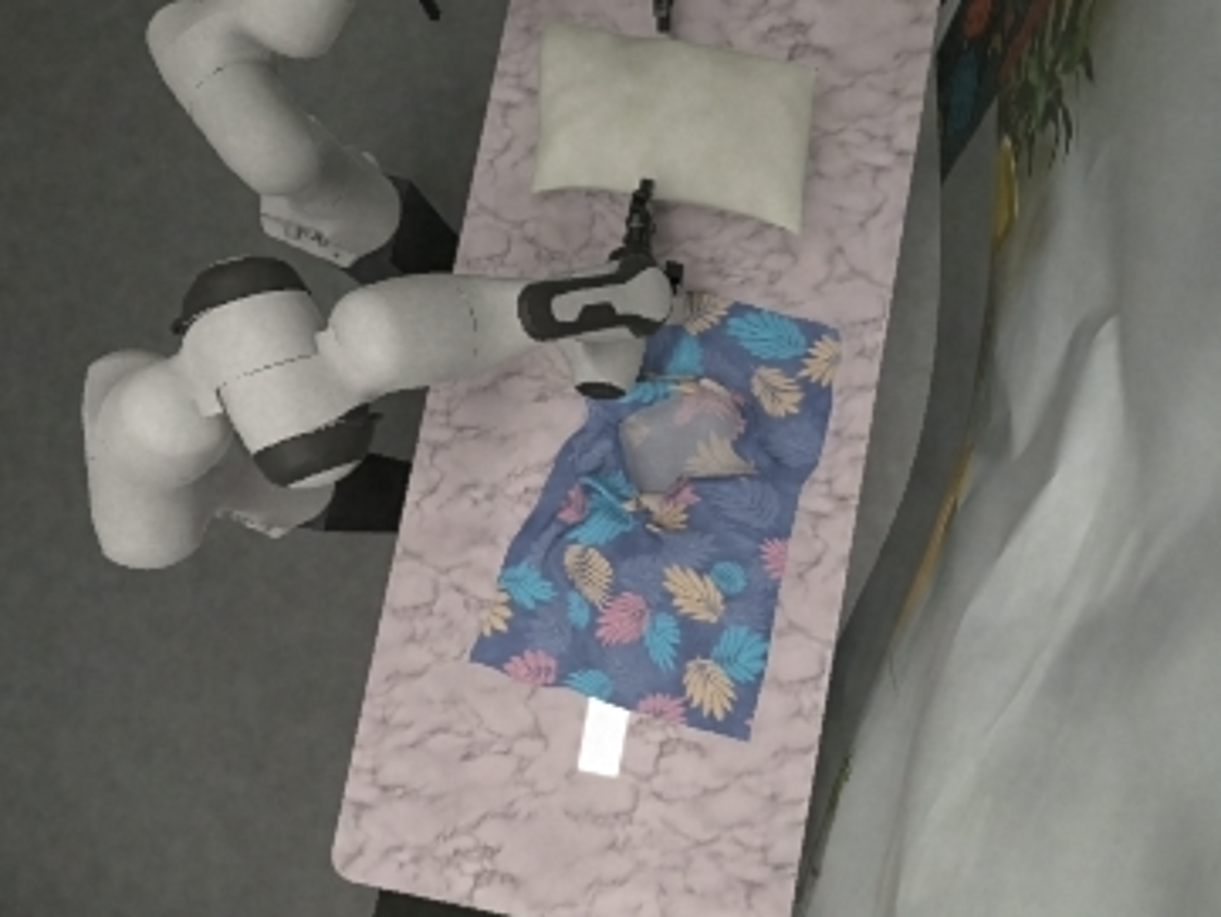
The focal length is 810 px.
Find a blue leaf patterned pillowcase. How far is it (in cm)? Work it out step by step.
Position in the image: (627, 532)
Opposite edges: (608, 703), (713, 294)
Size in pixels = √((713 − 608)² + (703 − 294)²) = 422 px
Physical size ≈ 65.6 cm
Depth = focal length × physical size ÷ size in pixels = 810 × 65.6 ÷ 422 = 125.9 cm
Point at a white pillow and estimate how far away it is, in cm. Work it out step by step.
Position in the image: (644, 120)
Opposite edges: (538, 104), (807, 149)
Size in pixels = √((807 − 538)² + (149 − 104)²) = 273 px
Physical size ≈ 41.5 cm
Depth = focal length × physical size ÷ size in pixels = 810 × 41.5 ÷ 273 = 123.1 cm
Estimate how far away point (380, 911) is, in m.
1.937
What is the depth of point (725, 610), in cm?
124.6
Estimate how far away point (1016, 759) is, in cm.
75.8
